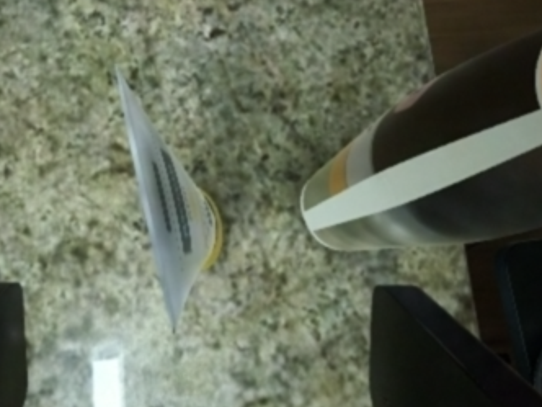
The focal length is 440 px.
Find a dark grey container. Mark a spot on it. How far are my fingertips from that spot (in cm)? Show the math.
Where the fingertips would meet: at (199, 334), depth ≈ 7.6 cm
Dark grey container: at (431, 144), depth ≈ 10.7 cm
Forward = object depth - fingertip depth = 10.7 - 7.6 = 3.1 cm
Right of the fingertips ≈ 5.6 cm
Down from the fingertips ≈ -3.5 cm
Total distance = sqrt(forward^2 + right^2 + down^2) = sqrt(3.1^2 + 5.6^2 + (-3.5)^2) = 7.3 cm
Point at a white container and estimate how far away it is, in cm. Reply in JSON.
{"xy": [168, 188], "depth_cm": 11.9}
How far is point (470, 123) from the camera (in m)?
0.096
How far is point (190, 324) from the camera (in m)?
0.244
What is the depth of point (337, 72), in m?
0.270
